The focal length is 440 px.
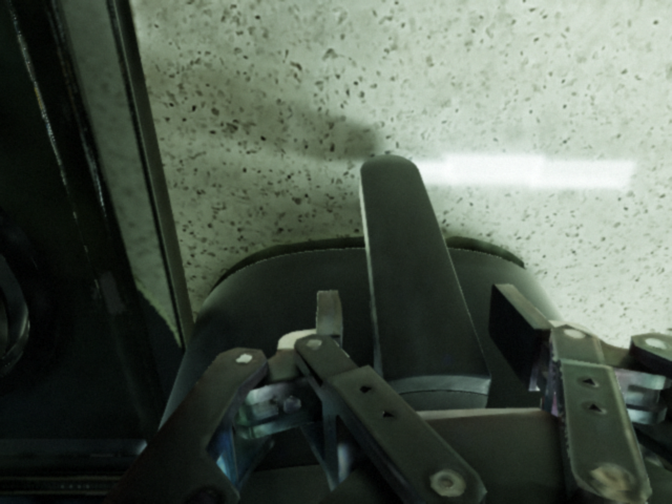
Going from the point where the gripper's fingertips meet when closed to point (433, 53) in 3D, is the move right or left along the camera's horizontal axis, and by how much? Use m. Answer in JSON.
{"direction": "right", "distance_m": 0.022}

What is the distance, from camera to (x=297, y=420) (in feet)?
0.385

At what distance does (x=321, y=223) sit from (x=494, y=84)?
0.127m

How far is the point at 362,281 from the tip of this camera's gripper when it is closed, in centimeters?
7.7

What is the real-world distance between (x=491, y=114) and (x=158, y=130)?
0.622 feet

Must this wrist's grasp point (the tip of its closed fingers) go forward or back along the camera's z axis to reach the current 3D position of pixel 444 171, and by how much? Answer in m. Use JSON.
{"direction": "forward", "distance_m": 0.093}

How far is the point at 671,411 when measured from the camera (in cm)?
11.8

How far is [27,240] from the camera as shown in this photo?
22.3 cm

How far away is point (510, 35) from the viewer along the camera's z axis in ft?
0.740

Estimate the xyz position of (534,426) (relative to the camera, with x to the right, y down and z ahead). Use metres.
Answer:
(0.041, 0.036, 0.090)

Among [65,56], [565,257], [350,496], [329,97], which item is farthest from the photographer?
[565,257]

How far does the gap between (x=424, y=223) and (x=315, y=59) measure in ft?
0.360

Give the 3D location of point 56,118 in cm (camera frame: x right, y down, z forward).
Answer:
(-11.6, -5.6, 18.1)

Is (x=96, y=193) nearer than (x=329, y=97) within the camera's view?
Yes

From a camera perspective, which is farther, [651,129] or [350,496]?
[651,129]

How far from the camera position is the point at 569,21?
0.223 metres

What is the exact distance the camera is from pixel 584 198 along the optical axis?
273mm

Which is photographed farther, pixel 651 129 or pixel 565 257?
pixel 565 257

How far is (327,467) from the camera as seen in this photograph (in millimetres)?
106

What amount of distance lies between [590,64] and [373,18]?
0.120 meters

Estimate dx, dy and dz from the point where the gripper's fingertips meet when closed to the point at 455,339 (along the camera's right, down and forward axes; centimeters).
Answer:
(1.0, 0.8, -2.7)

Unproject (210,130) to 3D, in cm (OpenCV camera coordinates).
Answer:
(-7.2, -6.9, 24.8)

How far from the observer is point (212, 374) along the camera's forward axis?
106 millimetres

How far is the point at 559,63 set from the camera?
0.233m

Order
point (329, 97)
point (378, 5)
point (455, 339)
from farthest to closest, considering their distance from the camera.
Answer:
point (329, 97) > point (378, 5) > point (455, 339)

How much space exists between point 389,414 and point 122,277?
182 millimetres

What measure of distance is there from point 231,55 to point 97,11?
0.063 m
